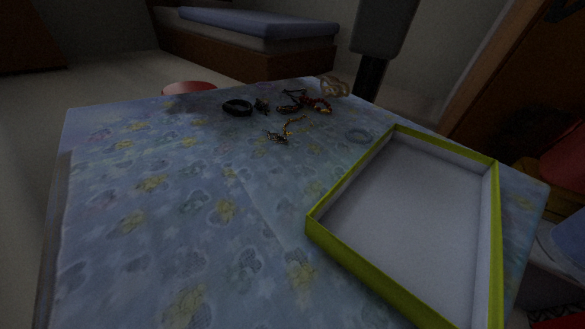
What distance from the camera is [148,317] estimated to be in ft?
0.475

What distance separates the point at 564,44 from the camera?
57.8cm

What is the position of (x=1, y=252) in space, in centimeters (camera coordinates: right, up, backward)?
(-92.5, -27.9, -60.5)

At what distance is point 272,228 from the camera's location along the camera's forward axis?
0.691ft

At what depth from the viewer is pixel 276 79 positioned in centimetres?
182.5

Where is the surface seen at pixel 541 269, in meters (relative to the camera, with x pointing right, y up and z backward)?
(0.666, -0.280, -0.509)

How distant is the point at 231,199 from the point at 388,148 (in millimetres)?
285

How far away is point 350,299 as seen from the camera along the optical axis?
0.166m

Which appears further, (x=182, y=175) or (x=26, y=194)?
(x=26, y=194)

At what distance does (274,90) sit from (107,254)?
46.9cm

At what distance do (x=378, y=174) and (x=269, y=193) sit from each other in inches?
6.71

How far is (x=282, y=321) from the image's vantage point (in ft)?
0.493

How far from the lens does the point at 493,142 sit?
30.30 inches

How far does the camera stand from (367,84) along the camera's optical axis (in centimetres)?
81.6

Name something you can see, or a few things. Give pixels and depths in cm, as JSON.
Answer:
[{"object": "box tray", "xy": [415, 260], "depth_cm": 19.6}, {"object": "blue spiral hair tie", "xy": [364, 142], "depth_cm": 35.6}, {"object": "brown bead jewelry", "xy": [287, 110], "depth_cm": 41.8}, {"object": "black fitness band", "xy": [229, 110], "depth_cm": 38.7}, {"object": "red bead bracelet", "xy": [312, 102], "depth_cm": 44.9}]

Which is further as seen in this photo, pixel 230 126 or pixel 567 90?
pixel 567 90

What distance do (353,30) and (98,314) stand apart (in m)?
0.825
